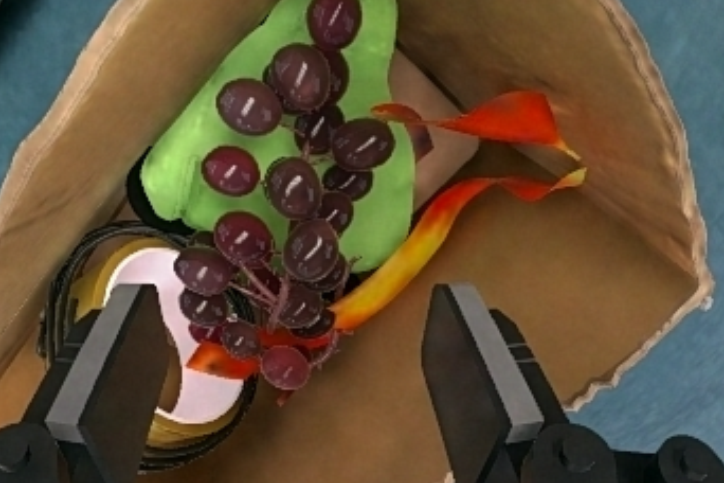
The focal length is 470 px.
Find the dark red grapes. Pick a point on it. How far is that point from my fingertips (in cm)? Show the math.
Where the fingertips would meet: at (295, 332), depth: about 8.9 cm
Dark red grapes: at (214, 259), depth: about 17.4 cm
Forward = object depth - fingertip depth = 17.4 - 8.9 = 8.5 cm
Right of the fingertips: about -3.0 cm
Down from the fingertips: about -1.1 cm
Straight-line distance = sqrt(forward^2 + right^2 + down^2) = sqrt(8.5^2 + (-3.0)^2 + (-1.1)^2) = 9.1 cm
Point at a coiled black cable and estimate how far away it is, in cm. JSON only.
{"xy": [89, 242], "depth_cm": 19.1}
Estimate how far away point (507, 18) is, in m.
0.096
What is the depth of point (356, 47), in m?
0.156
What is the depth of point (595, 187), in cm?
12.5
